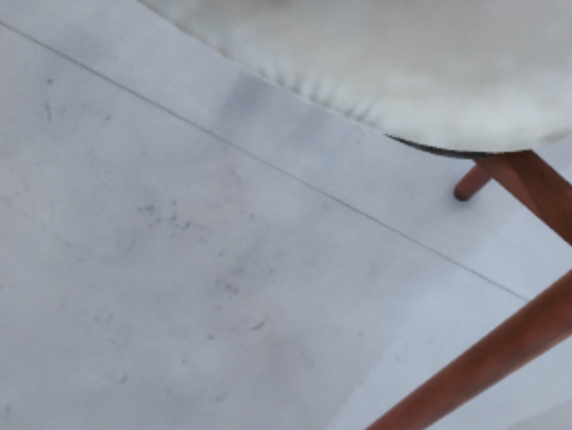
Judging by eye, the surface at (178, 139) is 93 centimetres from the camera.
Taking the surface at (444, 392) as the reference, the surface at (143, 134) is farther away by 27 centimetres.
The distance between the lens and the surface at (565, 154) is 112 centimetres.
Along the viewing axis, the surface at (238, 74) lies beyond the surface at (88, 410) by 20 centimetres.
